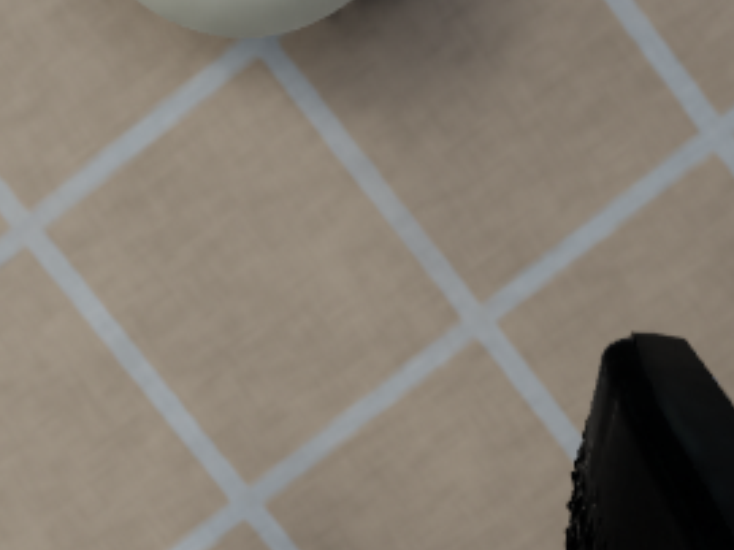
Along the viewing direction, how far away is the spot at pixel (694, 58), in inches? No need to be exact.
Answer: 7 inches.
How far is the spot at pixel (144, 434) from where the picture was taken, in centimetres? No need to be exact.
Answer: 18 centimetres.
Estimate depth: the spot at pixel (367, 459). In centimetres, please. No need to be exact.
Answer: 18 centimetres.
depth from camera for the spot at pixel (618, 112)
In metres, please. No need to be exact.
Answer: 0.17 metres.
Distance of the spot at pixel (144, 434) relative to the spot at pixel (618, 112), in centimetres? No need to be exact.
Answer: 8 centimetres.
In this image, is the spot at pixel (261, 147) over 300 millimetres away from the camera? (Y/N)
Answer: N.
